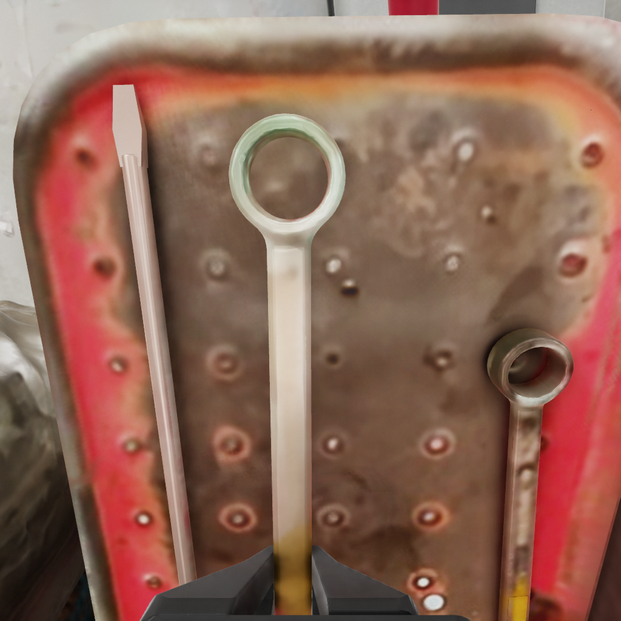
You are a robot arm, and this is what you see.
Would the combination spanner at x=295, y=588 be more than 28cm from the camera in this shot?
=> no
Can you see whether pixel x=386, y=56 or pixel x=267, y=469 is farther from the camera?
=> pixel x=267, y=469
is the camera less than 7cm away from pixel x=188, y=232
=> no
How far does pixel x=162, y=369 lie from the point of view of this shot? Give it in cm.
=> 15.3
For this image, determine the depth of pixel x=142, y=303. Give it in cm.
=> 14.6
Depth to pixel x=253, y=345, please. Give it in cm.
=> 16.2
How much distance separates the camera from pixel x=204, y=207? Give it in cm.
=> 14.5
